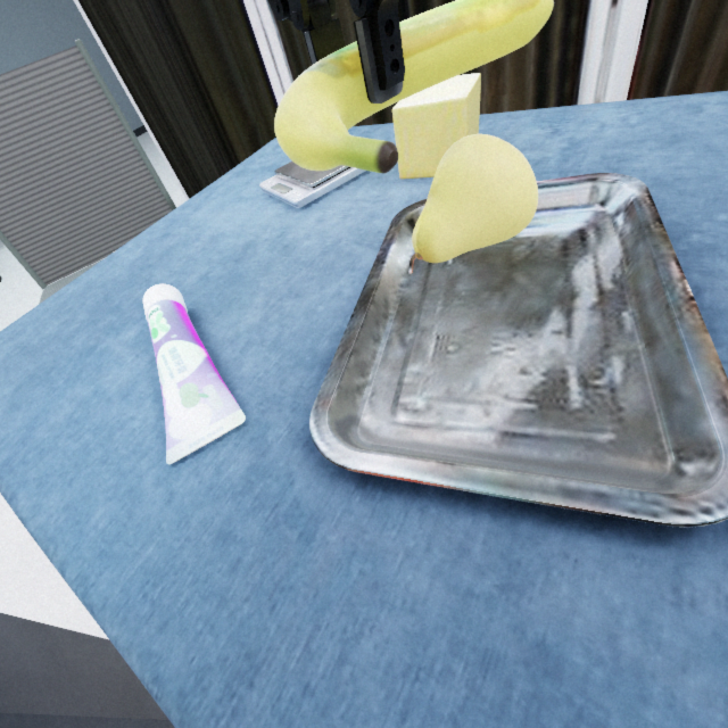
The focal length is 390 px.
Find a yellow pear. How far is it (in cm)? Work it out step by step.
Pixel: (470, 207)
Edge pixels: (445, 151), (479, 247)
Size in pixels = √((479 - 445)² + (247 - 151)²) = 102 px
Physical size ≈ 7.0 cm
Depth = focal length · physical size / size in pixels = 390 · 7.0 / 102 = 26.8 cm
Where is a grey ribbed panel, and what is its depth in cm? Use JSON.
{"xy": [56, 157], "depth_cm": 112.5}
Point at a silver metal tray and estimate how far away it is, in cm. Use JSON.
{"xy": [471, 393], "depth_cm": 21.3}
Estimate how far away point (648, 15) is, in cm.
47.6
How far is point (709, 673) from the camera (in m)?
0.122
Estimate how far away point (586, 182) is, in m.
0.298
